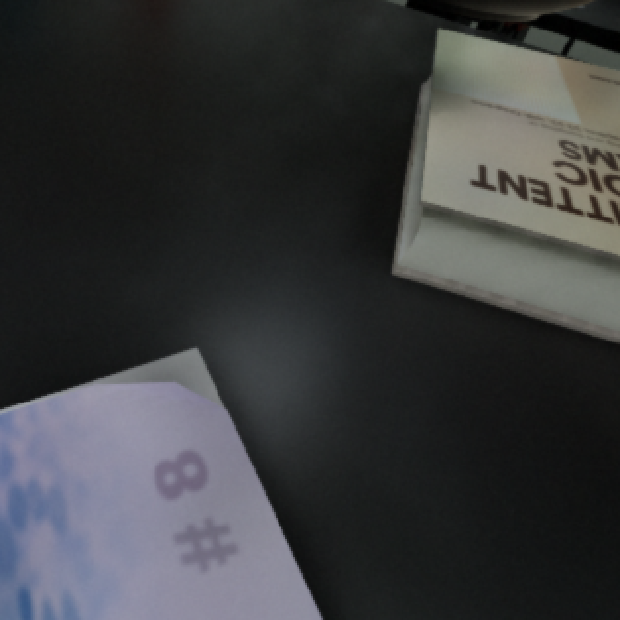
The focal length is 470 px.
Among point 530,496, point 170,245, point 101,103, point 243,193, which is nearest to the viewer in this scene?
point 530,496

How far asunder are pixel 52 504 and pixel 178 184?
188 millimetres

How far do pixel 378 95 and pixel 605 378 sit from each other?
0.27 meters

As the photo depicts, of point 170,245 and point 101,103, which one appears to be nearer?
point 170,245

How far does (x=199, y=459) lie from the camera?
13.4 centimetres

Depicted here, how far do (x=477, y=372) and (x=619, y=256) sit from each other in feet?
0.24

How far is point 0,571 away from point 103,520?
0.03 metres

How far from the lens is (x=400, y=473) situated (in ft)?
0.57

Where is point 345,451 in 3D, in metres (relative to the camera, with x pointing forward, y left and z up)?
(0.174, -0.010, -0.052)

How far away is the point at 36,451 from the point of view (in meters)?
0.12

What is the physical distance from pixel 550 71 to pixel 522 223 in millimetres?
205

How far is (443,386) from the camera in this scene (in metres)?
0.21

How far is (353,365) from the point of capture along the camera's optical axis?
202 mm

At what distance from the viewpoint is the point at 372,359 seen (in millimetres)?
207

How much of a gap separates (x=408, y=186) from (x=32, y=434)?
25.1cm

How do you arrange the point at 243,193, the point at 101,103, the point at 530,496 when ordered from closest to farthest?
the point at 530,496, the point at 243,193, the point at 101,103

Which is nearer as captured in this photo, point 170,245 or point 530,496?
point 530,496

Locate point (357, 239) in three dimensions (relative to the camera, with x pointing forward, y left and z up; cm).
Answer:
(26.0, -2.1, 3.8)

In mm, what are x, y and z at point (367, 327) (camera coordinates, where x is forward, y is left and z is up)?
(219, -22, -8)

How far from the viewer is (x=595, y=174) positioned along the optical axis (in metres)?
0.27

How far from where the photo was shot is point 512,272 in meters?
0.24

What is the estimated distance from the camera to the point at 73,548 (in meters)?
0.11
